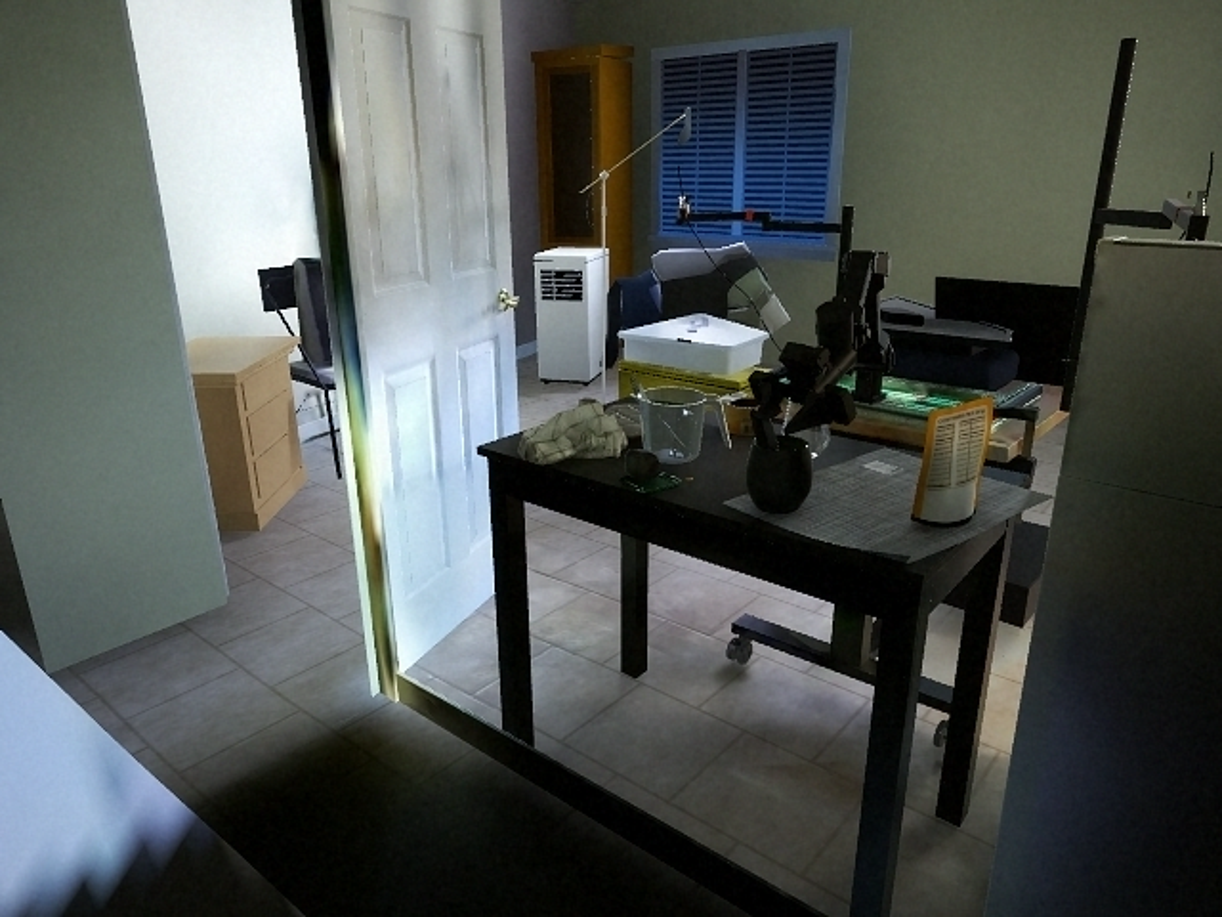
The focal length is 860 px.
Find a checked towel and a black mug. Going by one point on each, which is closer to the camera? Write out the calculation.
Checked towel: at (600, 440), depth ≈ 163.4 cm
Black mug: at (778, 486), depth ≈ 132.6 cm
Depths: 132.6 < 163.4
Closer: black mug
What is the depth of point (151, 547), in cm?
247.3
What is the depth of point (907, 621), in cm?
121.1
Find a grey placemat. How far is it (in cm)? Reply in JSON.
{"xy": [871, 490], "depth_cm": 146.1}
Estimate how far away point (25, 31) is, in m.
2.004
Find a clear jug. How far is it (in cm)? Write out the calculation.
Location: (669, 438)
Edges: (641, 431), (723, 411)
Apparent size = √((723 − 641)² + (431 − 411)²) = 84 px
Real size ≈ 15.5 cm
Distance = focal length × real size ÷ apparent size = 860 × 15.5 ÷ 84 = 158.7 cm
